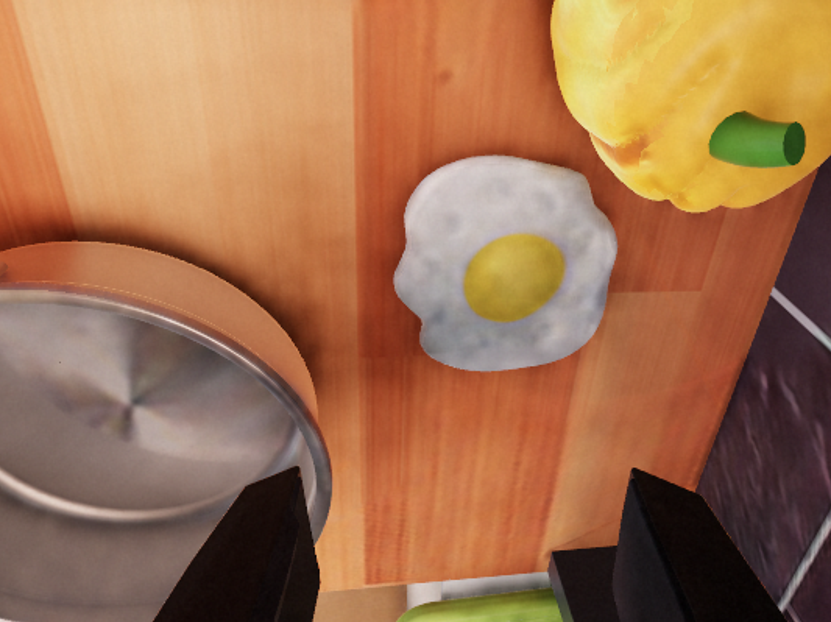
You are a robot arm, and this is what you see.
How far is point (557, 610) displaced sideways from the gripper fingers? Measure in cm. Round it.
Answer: 3 cm right.
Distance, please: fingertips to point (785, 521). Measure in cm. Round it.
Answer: 10 cm.
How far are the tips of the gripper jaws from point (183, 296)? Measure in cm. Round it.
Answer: 7 cm.
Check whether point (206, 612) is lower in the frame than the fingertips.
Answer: Yes.
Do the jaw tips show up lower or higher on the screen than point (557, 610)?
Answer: Higher.
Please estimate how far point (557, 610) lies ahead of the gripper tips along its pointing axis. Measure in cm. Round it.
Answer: 6 cm.
